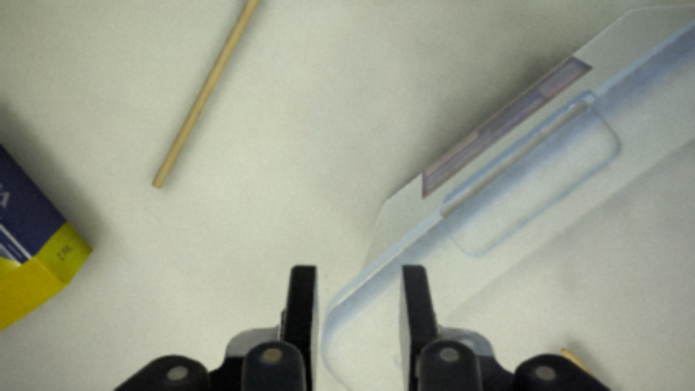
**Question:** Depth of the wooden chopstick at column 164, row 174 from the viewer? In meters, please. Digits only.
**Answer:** 0.356

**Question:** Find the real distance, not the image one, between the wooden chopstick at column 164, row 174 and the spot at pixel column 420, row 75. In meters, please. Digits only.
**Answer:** 0.140

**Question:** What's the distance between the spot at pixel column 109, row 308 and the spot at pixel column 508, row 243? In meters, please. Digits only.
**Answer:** 0.257

